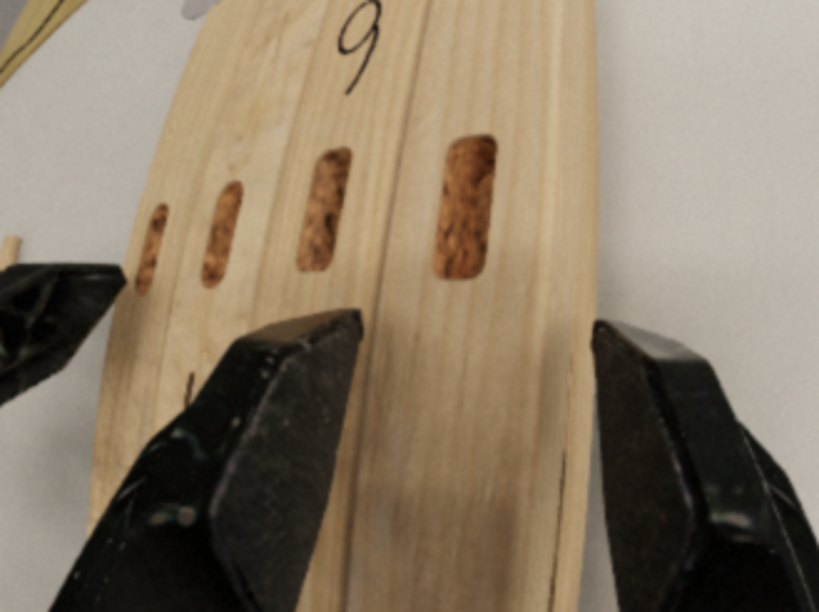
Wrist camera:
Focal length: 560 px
### Does the extended centerline of the gripper come within 0.016 m of the spot at pixel [588, 125]?
no

### Horizontal and vertical move so the jaws point at the slotted wooden plank seen at [197, 110] in meters?
left: 0.093 / up: 0.024

### I need to center on the spot at pixel [382, 284]. Shift left or right?
left

### How far does the slotted wooden plank seen at [197, 110] lie from the point of view of this shot in meters? Just the number.
0.157

